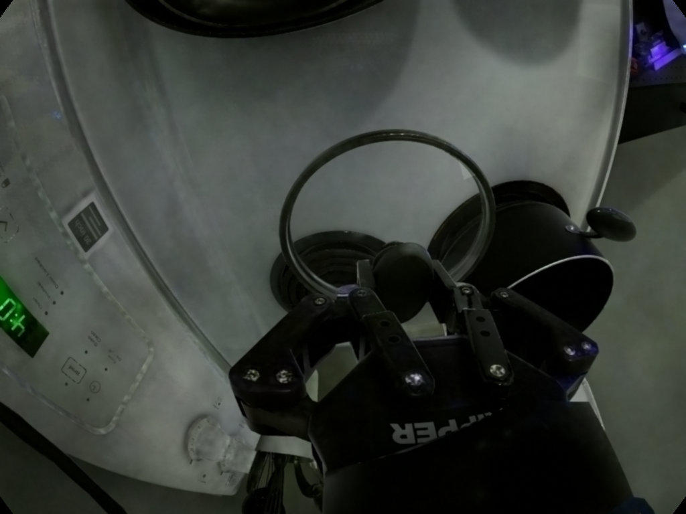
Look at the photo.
How far off is the black utensil @ (306, 491) from whoever took this picture? Tell me briefly.
Around 40.0 cm.

How long would a straight line from pixel (565, 300) to the black utensil @ (306, 491) be? Answer in a sentence.
That's roughly 54.2 cm.

Does pixel (415, 107) lie farther from the camera than pixel (330, 49)?
yes

Is pixel (282, 267) further back in the scene than pixel (486, 53)?
yes

From this vantage point, how far off is pixel (256, 121)? Tell me briefly.
Roughly 24.7 cm.

Camera distance of pixel (128, 448)? Tell me briefly.
Roughly 15.5 cm.

what is distance between pixel (282, 267) and pixel (128, 448)
Answer in a sentence.
It's about 27.5 cm.

